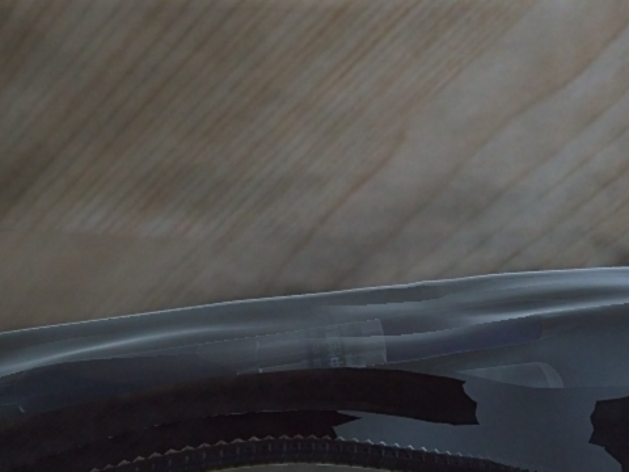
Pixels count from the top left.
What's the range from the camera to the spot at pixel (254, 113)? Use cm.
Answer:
It's about 12.0 cm away.
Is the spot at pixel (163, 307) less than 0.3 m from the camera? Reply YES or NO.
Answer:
YES
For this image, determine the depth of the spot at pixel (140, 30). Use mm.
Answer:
I'd say 115 mm.
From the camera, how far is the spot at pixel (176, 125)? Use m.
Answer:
Close to 0.121 m.
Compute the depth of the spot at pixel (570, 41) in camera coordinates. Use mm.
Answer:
Somewhere near 119 mm.
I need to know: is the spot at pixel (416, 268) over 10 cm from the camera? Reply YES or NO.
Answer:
YES
